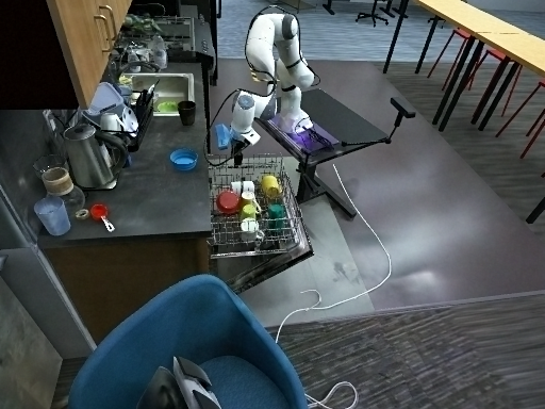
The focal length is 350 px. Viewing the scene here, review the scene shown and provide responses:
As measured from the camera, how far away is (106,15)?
1.205 meters

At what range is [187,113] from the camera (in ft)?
5.898

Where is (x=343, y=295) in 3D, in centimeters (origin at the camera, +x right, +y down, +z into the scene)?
(44.1, 56.7, 218.2)

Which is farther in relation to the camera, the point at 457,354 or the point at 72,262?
the point at 457,354

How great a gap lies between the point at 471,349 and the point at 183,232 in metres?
1.768

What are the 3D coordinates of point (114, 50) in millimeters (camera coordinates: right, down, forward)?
(-1056, -1027, 2338)

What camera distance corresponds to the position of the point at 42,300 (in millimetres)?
1427

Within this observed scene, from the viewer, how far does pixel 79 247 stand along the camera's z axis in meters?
1.304

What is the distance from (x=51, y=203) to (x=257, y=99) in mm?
872

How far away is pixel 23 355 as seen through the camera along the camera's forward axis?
4.624ft

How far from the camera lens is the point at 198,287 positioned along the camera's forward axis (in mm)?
1241

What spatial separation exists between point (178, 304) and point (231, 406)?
443 millimetres

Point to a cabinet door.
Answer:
[83, 58]

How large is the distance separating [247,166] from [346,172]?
1.509 m

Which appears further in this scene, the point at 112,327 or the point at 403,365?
the point at 403,365

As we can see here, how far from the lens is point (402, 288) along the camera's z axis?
89.27 inches

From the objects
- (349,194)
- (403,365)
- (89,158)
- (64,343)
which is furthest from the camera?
(349,194)

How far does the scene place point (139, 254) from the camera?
1387 mm
